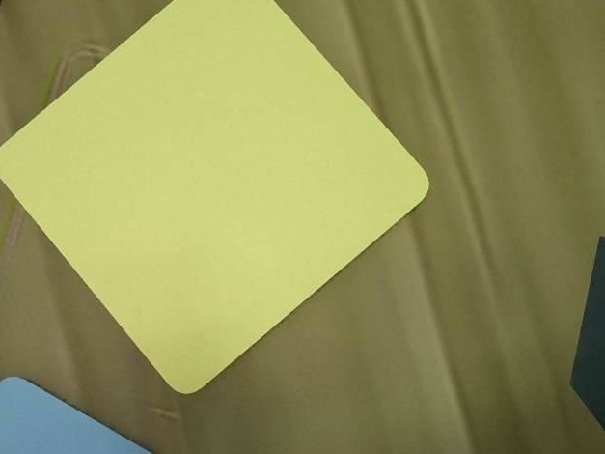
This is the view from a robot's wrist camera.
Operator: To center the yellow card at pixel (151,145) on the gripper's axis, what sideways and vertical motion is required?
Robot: 28 mm to the left; 1 mm up.
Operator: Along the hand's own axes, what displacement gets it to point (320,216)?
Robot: 12 mm to the right; 14 mm down; 70 mm forward.
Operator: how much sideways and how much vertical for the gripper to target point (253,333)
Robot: 3 mm to the left; 38 mm down.
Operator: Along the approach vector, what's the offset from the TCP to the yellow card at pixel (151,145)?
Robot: 77 mm.
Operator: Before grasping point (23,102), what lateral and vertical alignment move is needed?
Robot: 60 mm to the left; 10 mm up.
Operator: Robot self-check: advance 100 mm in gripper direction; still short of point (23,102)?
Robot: Nope.
